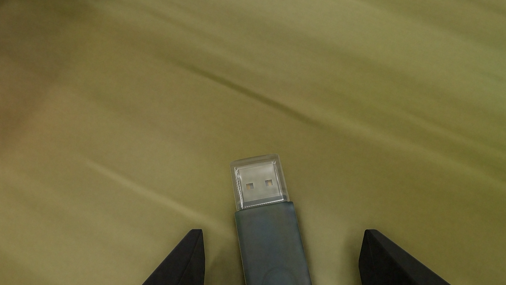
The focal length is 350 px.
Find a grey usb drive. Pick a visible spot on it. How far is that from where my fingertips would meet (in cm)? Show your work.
Where the fingertips would meet: at (282, 245), depth ~ 9.7 cm
Grey usb drive: at (280, 231), depth ~ 10.2 cm
Ahead = object depth - fingertip depth = 10.2 - 9.7 = 0.5 cm
Right of the fingertips ~ 0.0 cm
Down from the fingertips ~ -0.3 cm
Total distance = sqrt(ahead**2 + right**2 + down**2) = sqrt(0.5**2 + 0.0**2 + (-0.3)**2) = 0.6 cm
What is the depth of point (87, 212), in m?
0.11
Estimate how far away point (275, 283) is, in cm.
9.7
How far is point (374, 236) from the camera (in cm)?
8.7
